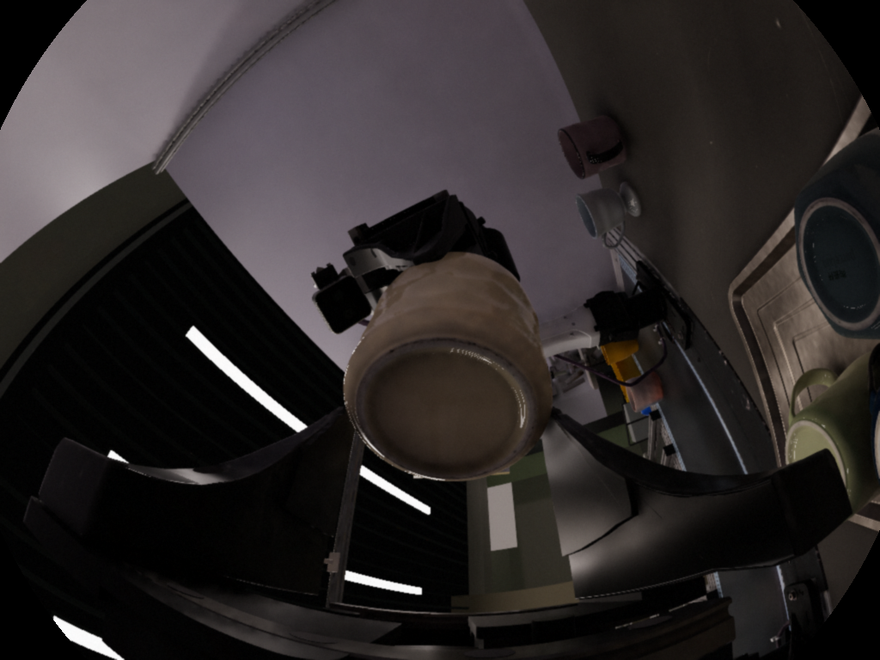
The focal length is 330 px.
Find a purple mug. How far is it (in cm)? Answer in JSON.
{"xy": [588, 146], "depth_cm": 40.1}
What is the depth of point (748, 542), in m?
0.026
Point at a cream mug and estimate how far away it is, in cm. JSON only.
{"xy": [464, 379], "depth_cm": 11.5}
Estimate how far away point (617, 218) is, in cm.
47.9
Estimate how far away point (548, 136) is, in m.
0.614
